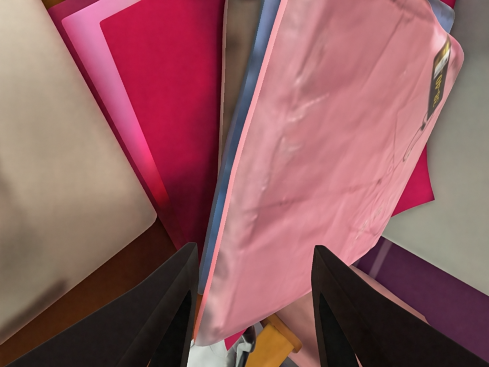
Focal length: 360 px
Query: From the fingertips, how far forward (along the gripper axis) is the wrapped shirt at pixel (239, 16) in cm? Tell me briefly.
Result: Around 11.9 cm to go.
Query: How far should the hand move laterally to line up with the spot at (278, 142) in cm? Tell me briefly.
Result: Maybe 1.3 cm to the right.
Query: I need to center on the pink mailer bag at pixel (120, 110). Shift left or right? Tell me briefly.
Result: Left, as far as I can tell.
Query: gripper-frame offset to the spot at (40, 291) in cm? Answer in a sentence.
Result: That's 10.8 cm to the left, 6.0 cm down and 4.1 cm forward.
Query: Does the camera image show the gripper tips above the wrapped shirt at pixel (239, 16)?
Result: No.
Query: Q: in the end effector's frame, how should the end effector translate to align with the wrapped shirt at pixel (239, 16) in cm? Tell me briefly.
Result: Jog 1.0 cm to the left and 6.1 cm up.
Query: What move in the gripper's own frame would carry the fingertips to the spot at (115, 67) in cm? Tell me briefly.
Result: 6.9 cm to the left, 4.1 cm up and 9.0 cm forward.
